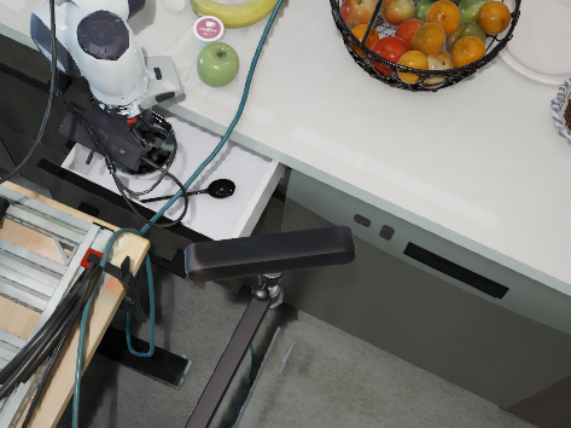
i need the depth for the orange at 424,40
1.26 metres.
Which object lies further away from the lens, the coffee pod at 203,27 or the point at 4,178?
The coffee pod at 203,27.
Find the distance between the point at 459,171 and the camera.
1.30 metres.
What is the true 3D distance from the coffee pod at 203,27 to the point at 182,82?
0.10 metres.
